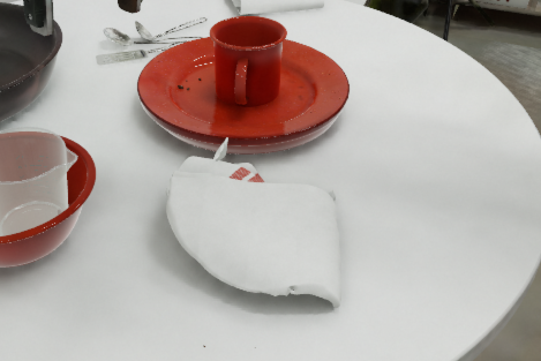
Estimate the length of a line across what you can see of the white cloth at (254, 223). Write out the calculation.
Physical size ≈ 17.3 cm
Endpoints: (168, 181), (341, 266)
Apparent size = √((341 − 168)² + (266 − 181)²) = 193 px
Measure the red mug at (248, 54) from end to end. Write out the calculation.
Physical size ≈ 11.6 cm
Endpoints: (248, 16), (248, 107)
Apparent size = 107 − 16 = 91 px
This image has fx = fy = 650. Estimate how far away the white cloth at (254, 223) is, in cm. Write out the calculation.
Distance from the camera = focal length × physical size ÷ apparent size = 650 × 17.3 ÷ 193 = 58.3 cm
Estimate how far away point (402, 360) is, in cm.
50.0
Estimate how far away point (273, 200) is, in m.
0.608
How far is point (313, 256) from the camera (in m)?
0.556
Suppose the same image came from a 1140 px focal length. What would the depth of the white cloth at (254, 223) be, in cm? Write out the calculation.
Distance from the camera = focal length × physical size ÷ apparent size = 1140 × 17.3 ÷ 193 = 102.2 cm
